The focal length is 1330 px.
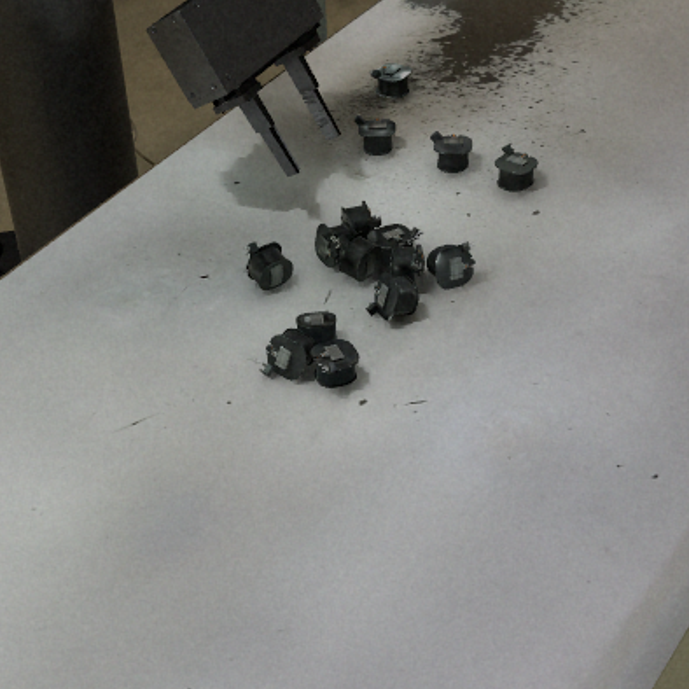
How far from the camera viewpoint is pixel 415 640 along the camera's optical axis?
2.552 ft

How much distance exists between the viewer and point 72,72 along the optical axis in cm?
140.5

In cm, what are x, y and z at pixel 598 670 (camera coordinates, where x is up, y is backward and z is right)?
(-18.4, -75.9, 14.3)

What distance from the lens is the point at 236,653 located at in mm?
773

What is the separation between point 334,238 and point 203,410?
19.7 cm

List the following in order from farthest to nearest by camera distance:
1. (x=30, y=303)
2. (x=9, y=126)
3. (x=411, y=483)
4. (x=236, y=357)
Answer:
1. (x=9, y=126)
2. (x=30, y=303)
3. (x=236, y=357)
4. (x=411, y=483)

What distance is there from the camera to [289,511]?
0.86 meters

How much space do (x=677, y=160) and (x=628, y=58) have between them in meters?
0.20

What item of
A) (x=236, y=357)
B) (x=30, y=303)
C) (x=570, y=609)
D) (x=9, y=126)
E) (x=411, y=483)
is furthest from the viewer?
(x=9, y=126)

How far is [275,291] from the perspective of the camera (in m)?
1.06

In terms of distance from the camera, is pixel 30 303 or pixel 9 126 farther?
pixel 9 126

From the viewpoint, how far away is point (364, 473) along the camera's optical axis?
35.14 inches

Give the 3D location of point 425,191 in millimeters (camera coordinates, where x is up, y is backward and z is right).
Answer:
(133, -1175, 70)

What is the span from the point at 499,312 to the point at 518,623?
30.9 cm

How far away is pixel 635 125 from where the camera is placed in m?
1.25

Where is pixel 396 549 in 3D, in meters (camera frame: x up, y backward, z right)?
(-0.129, -0.836, 0.032)

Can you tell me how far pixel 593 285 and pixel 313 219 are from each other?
0.806 feet

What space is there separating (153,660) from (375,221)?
44.9 centimetres

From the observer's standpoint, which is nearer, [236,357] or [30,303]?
[236,357]

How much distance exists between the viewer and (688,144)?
122.0cm

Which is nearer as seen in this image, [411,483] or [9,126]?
[411,483]

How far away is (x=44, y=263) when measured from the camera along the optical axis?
3.638ft

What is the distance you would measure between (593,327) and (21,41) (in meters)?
0.70
